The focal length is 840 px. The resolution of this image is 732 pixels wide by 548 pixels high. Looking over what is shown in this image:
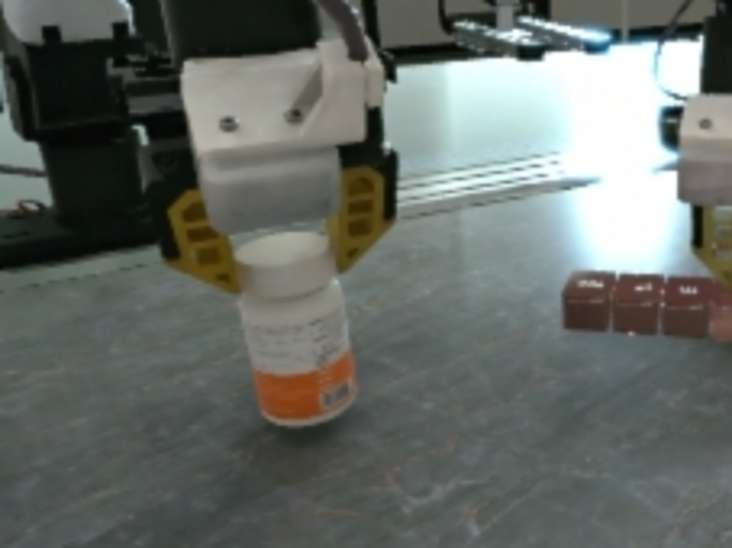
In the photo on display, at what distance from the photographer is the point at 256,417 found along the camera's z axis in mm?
443

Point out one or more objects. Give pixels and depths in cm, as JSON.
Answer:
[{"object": "white pill bottle cap", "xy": [282, 269], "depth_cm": 38.9}]

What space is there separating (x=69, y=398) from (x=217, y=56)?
219mm

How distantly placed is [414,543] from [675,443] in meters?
0.12

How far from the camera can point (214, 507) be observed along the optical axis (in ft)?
1.26

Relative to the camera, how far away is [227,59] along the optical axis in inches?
13.36

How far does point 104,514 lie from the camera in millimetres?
393

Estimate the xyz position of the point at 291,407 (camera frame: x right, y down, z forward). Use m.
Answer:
(-0.028, 0.061, 0.415)

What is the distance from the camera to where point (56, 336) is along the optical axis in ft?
1.82

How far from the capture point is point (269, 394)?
1.372 feet

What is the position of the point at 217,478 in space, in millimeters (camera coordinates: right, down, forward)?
(-57, 87, 402)

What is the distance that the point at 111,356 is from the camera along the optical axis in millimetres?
524

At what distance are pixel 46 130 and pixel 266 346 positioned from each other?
0.32 m

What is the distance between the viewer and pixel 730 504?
32.3 cm
